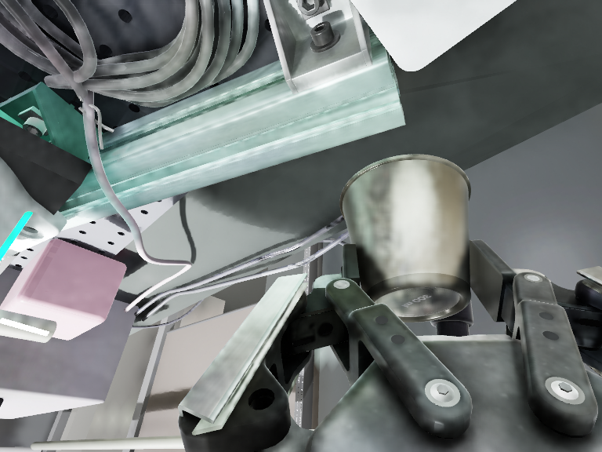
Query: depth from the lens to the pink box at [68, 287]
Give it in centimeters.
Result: Around 34.4 centimetres.
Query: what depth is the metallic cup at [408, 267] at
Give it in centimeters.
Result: 13.5 centimetres.
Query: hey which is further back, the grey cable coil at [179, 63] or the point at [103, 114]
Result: The point at [103, 114].
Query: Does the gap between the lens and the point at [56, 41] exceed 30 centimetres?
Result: No
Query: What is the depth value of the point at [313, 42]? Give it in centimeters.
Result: It's about 16.0 centimetres away.
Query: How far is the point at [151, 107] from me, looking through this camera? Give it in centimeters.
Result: Close to 22.1 centimetres.
